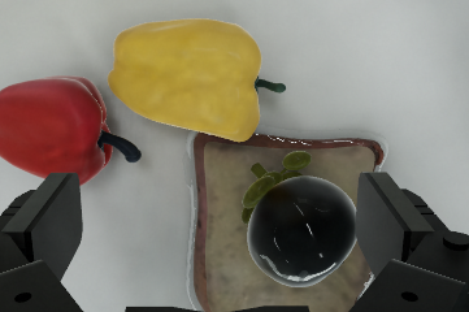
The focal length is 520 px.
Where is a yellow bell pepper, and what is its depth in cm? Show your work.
Location: (147, 69)
Opposite edges: (184, 128), (211, 19)
Size in pixels = sqrt((211 - 184)^2 + (128 - 19)^2) = 112 px
Physical size: about 6.0 cm
Depth = focal length * physical size / size in pixels = 520 * 6.0 / 112 = 27.9 cm
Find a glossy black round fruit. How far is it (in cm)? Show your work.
Location: (303, 245)
Opposite edges: (256, 180), (337, 268)
Size in pixels = sqrt((337 - 256)^2 + (268 - 180)^2) = 120 px
Physical size: about 6.3 cm
Depth = focal length * physical size / size in pixels = 520 * 6.3 / 120 = 27.3 cm
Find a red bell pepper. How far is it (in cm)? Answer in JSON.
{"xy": [35, 131], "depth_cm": 28.1}
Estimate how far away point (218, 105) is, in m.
0.274
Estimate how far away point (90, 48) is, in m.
0.333
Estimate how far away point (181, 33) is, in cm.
27.3
